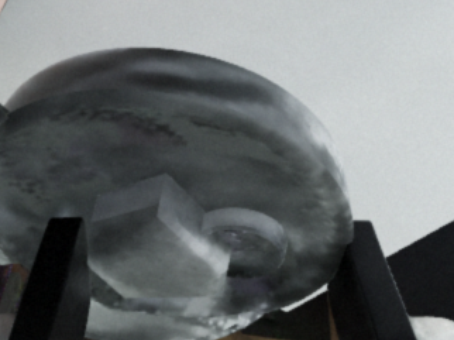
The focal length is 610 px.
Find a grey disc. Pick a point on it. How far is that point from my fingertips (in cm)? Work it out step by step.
Where the fingertips would meet: pixel (209, 240), depth: about 14.0 cm
Grey disc: pixel (226, 172), depth: about 11.9 cm
Ahead = object depth - fingertip depth = 11.9 - 14.0 = -2.1 cm
Right of the fingertips: about 0.3 cm
Down from the fingertips: about -1.5 cm
Straight-line distance = sqrt(ahead^2 + right^2 + down^2) = sqrt((-2.1)^2 + 0.3^2 + (-1.5)^2) = 2.6 cm
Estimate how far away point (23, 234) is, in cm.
14.5
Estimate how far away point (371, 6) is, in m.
0.399
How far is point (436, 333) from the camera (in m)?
0.106
